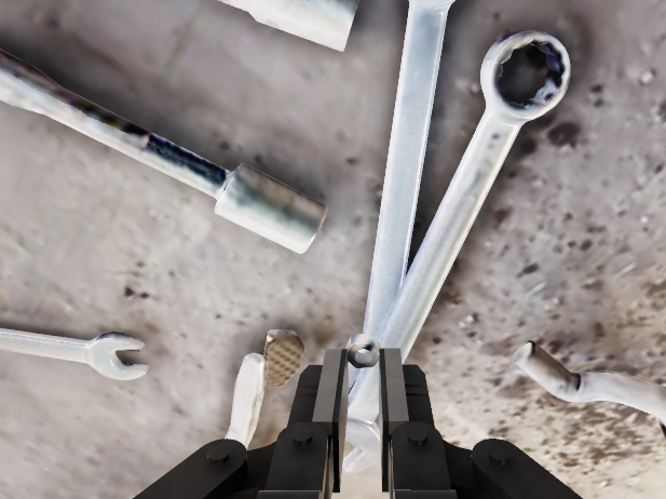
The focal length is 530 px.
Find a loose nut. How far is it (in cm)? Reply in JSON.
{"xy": [354, 358], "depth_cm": 16.5}
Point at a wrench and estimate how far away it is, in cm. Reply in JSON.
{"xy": [14, 340], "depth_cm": 23.9}
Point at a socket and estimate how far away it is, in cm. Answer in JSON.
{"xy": [306, 8], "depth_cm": 15.4}
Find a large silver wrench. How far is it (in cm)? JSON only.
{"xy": [399, 218], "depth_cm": 20.4}
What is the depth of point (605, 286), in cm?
22.8
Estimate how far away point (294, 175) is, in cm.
20.4
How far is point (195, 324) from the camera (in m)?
0.241
